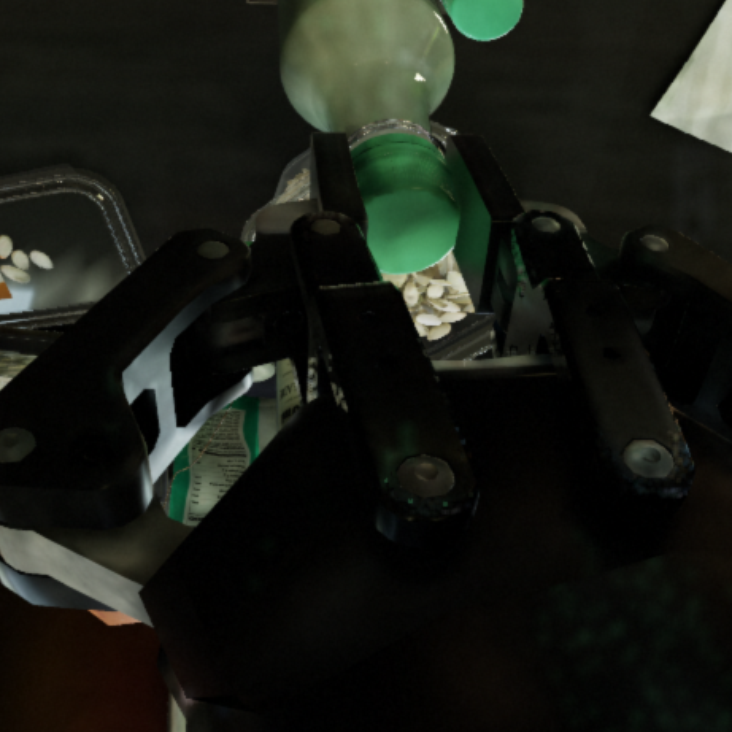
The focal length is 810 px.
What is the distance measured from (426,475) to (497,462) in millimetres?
14

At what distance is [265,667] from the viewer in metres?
0.07

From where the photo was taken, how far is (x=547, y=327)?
4.40 inches

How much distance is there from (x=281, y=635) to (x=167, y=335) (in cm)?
4.9

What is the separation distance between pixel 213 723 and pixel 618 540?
0.05m

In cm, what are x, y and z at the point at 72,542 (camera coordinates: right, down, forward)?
(-3.3, 2.1, 8.9)

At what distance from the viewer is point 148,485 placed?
0.09 metres

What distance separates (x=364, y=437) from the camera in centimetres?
8.9

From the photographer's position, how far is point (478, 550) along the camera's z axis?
0.280ft

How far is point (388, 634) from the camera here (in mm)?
77

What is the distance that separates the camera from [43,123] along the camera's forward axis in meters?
0.44

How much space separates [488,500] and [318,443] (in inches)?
0.84

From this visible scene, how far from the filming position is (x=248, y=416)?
0.63m

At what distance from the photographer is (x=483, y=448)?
98 mm

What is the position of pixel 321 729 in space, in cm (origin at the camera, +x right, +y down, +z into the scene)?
(-0.3, 2.6, 5.5)

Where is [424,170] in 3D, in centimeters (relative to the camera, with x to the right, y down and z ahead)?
(1.2, -3.9, 15.9)
